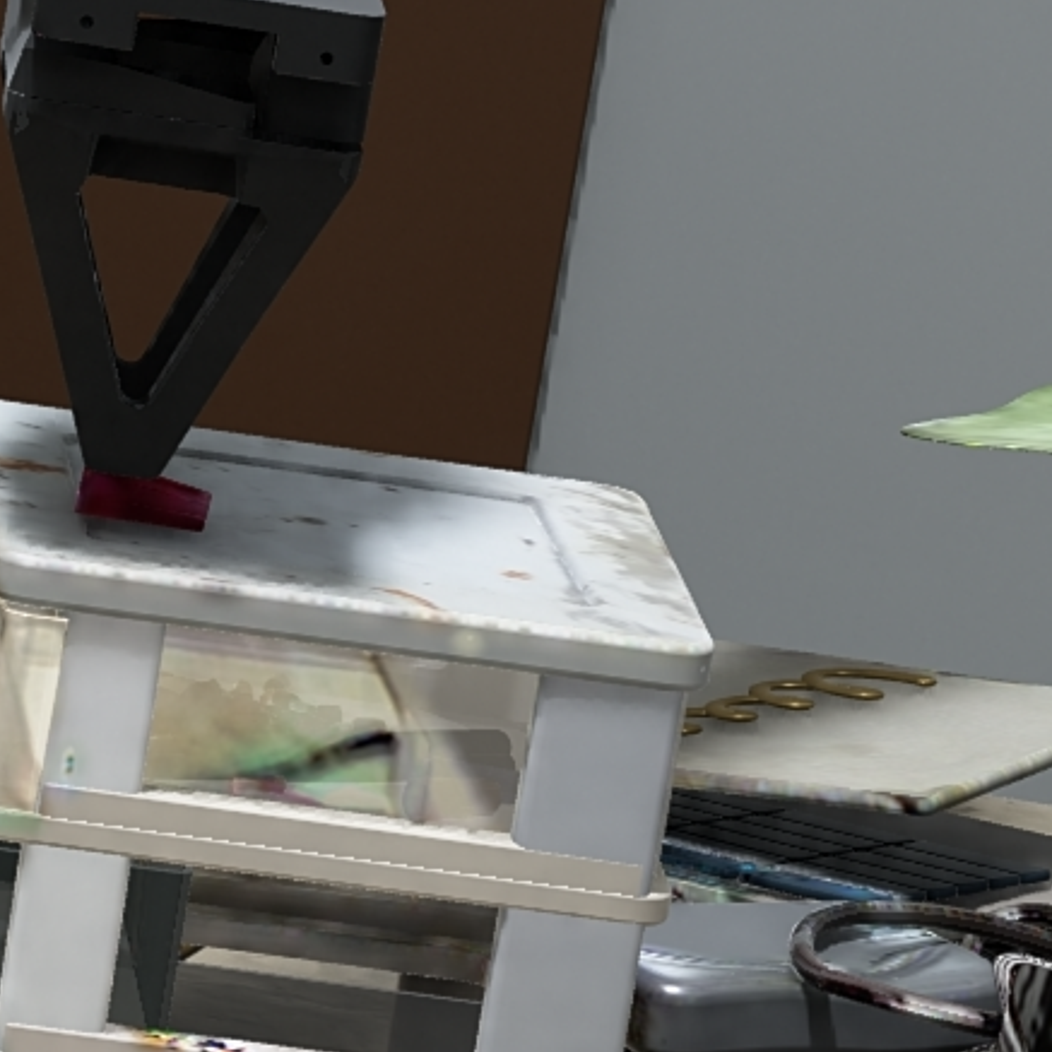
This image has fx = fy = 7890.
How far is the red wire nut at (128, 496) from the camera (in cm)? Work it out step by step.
Real size ~ 2.6 cm
Endpoints: (79, 490), (208, 508)
Apparent size = sqrt((208 - 79)**2 + (508 - 490)**2) = 130 px
Depth = focal length * real size / apparent size = 7890 * 2.6 / 130 = 157.8 cm
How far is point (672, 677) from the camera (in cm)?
150.2
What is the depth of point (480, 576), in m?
1.535
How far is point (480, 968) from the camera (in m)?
1.626
